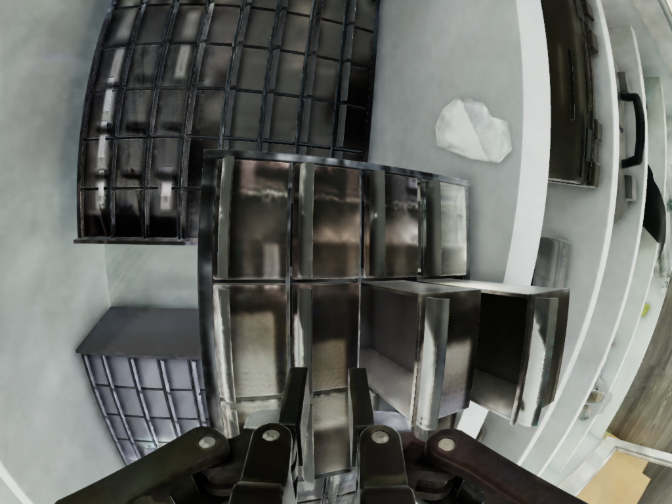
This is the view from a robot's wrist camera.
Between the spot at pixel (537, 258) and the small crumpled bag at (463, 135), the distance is 25.3 cm.
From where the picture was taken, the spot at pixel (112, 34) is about 23.5 cm away.
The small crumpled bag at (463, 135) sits 21.5 cm from the camera.
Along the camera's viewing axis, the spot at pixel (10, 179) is 16.9 cm out.
